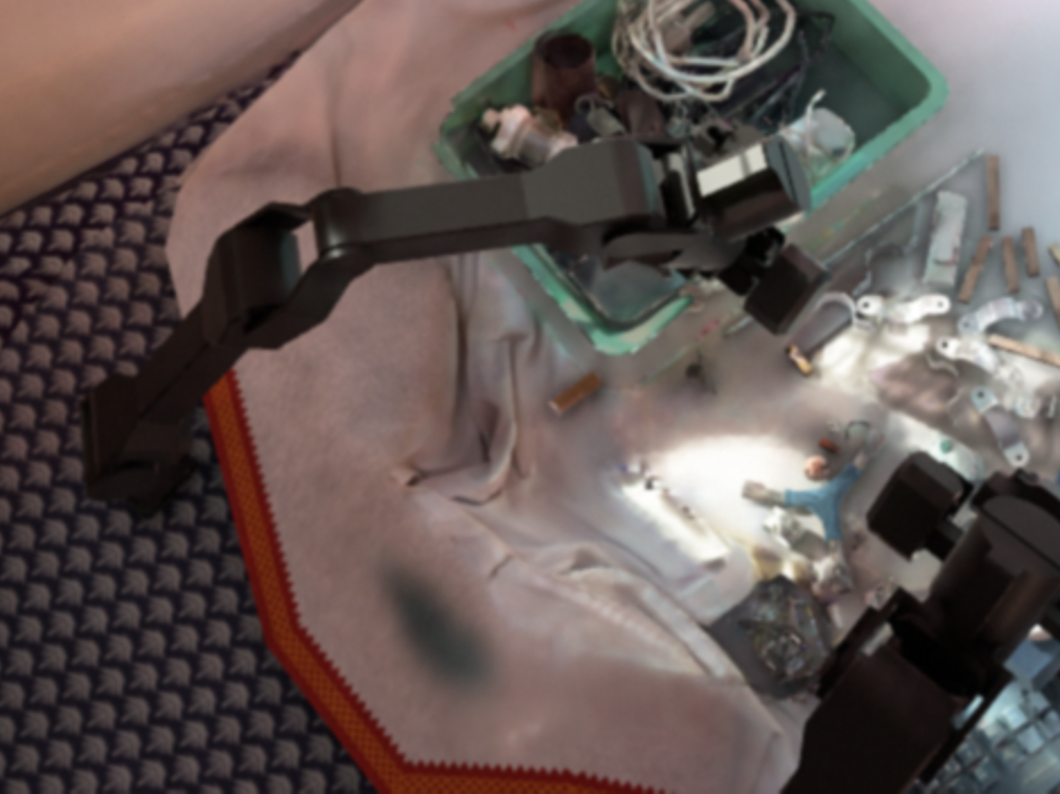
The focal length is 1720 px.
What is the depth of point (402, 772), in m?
1.371
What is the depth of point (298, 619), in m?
1.427
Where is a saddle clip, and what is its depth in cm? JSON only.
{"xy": [959, 350], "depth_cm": 145.3}
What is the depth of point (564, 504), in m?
1.434
